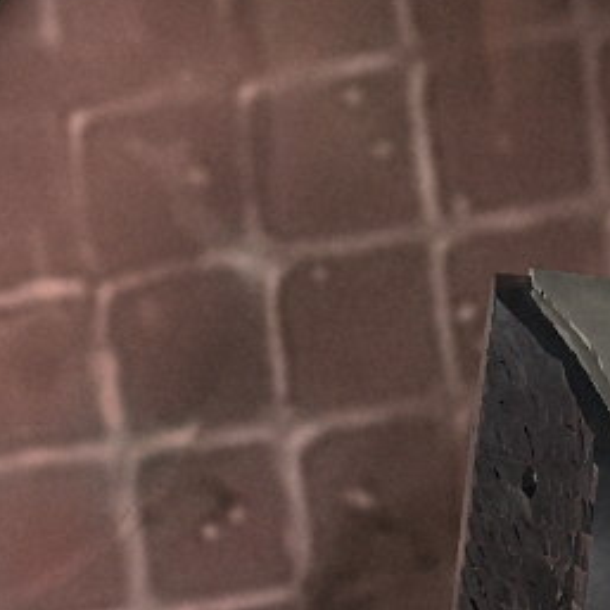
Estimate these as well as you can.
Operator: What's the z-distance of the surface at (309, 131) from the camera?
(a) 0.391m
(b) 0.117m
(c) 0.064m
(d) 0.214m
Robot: d
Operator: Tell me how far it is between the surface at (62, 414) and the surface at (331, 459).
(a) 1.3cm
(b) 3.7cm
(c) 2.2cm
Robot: b
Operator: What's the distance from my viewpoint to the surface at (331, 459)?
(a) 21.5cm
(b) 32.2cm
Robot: a
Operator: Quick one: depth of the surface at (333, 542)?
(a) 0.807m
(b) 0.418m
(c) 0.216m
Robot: c
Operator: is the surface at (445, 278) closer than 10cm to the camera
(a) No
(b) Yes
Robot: a
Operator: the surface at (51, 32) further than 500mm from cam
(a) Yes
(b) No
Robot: b
